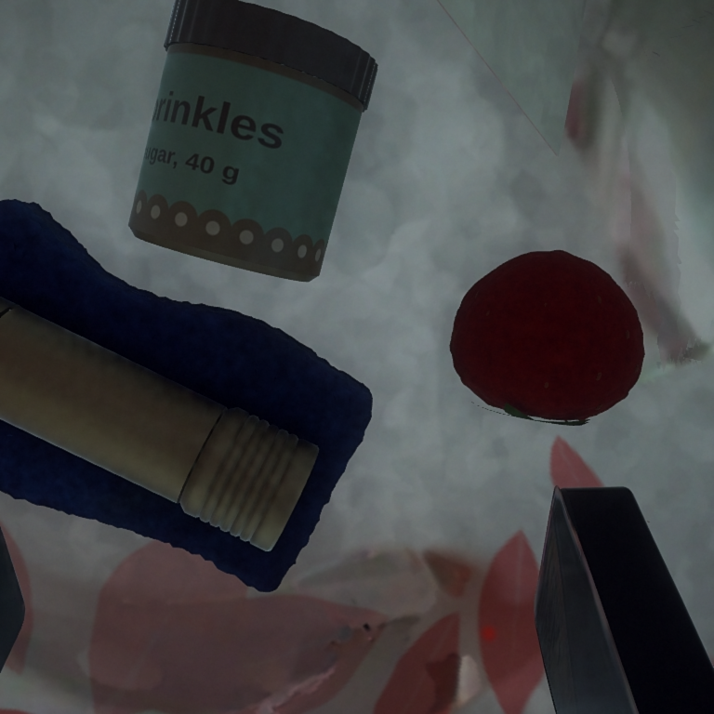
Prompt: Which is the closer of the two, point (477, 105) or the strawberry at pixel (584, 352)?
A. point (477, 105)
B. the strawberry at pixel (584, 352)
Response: B. the strawberry at pixel (584, 352)

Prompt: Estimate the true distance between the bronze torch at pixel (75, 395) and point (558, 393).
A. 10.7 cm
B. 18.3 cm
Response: A. 10.7 cm

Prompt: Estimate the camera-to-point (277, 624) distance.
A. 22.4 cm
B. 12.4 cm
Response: A. 22.4 cm

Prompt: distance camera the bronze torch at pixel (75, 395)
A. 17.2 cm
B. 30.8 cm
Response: A. 17.2 cm

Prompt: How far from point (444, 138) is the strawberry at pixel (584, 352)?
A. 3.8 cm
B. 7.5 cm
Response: B. 7.5 cm

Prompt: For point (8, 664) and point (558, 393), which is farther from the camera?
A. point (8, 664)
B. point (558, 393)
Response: A. point (8, 664)

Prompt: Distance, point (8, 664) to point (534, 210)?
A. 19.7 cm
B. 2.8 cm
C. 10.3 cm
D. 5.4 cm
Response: A. 19.7 cm

